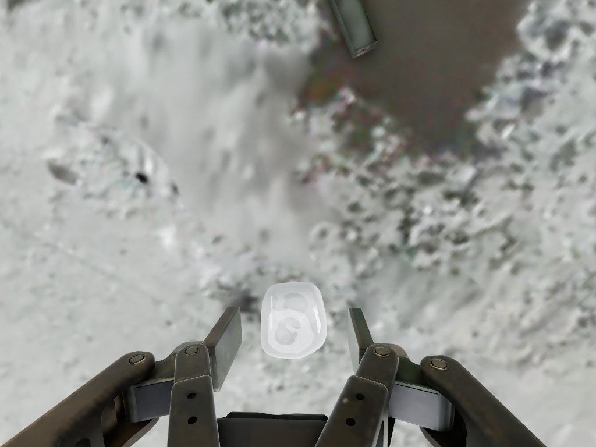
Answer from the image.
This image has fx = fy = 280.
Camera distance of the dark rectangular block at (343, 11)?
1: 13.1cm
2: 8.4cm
1
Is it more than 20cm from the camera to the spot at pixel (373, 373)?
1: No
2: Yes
1
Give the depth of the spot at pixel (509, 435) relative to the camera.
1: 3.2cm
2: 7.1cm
2
